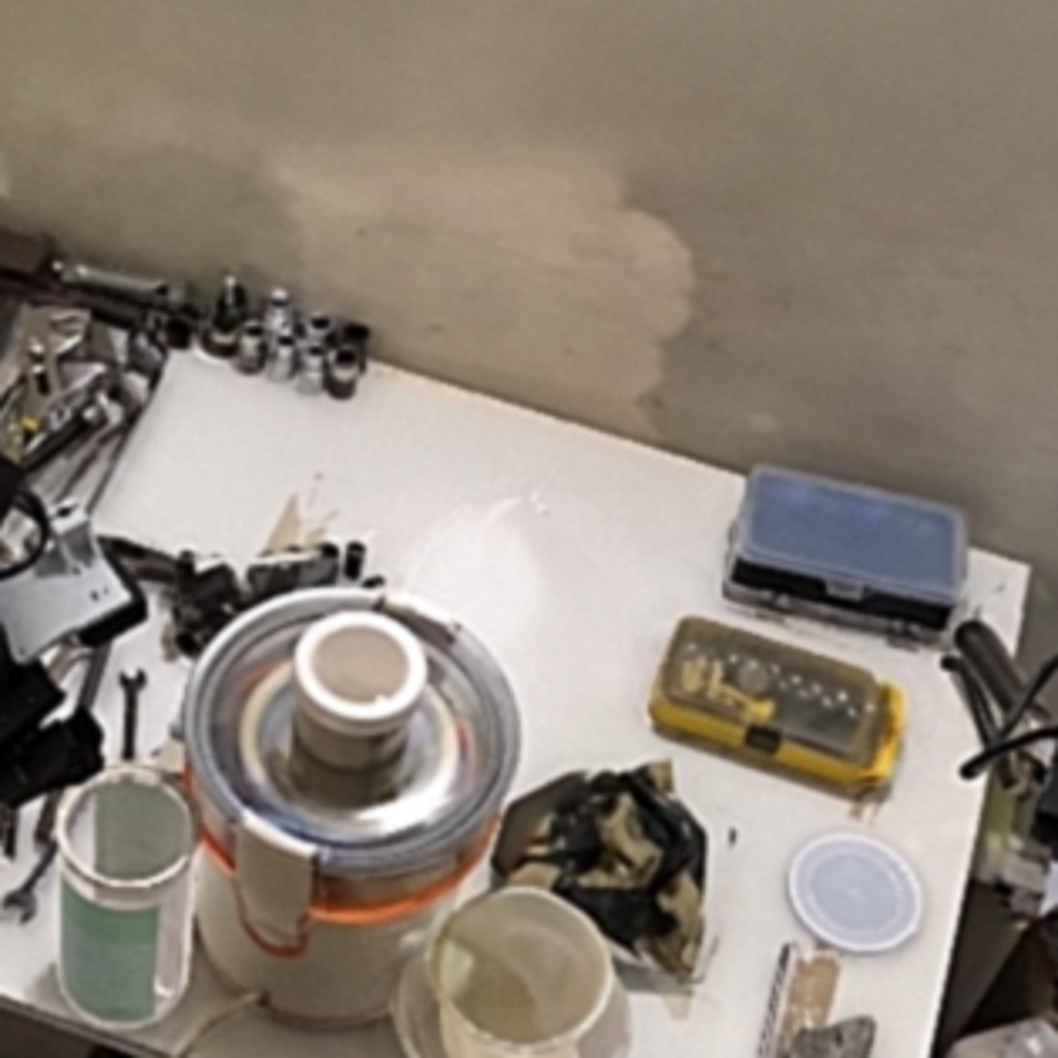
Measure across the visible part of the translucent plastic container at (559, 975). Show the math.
Real size ~ 10.1 cm
Edges: (439, 934), (580, 1035)
Size in pixels = sqrt((580 - 439)**2 + (1035 - 934)**2) = 173 px
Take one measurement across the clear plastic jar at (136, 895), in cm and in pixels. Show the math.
Real size ~ 8.1 cm
Edges: (57, 895), (194, 895)
Size in pixels = 194 - 57 = 137 px
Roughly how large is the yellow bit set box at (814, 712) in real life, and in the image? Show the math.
Real size ~ 16.8 cm
Edges: (662, 663), (899, 740)
Size in pixels = sqrt((899 - 662)**2 + (740 - 663)**2) = 249 px
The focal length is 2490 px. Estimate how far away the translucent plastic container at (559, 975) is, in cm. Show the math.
Depth = focal length * real size / size in pixels = 2490 * 10.1 / 173 = 145.4 cm
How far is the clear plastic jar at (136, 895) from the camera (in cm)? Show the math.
Depth = focal length * real size / size in pixels = 2490 * 8.1 / 137 = 147.2 cm
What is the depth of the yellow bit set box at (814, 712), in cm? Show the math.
Depth = focal length * real size / size in pixels = 2490 * 16.8 / 249 = 168.0 cm
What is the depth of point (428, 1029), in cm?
157.3
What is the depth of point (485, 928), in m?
1.516
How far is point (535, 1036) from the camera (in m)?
1.559
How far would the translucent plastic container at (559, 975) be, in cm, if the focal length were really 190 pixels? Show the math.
Depth = focal length * real size / size in pixels = 190 * 10.1 / 173 = 11.1 cm
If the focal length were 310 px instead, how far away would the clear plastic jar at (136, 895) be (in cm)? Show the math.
Depth = focal length * real size / size in pixels = 310 * 8.1 / 137 = 18.3 cm
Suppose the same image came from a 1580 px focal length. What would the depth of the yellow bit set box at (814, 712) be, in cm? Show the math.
Depth = focal length * real size / size in pixels = 1580 * 16.8 / 249 = 106.6 cm
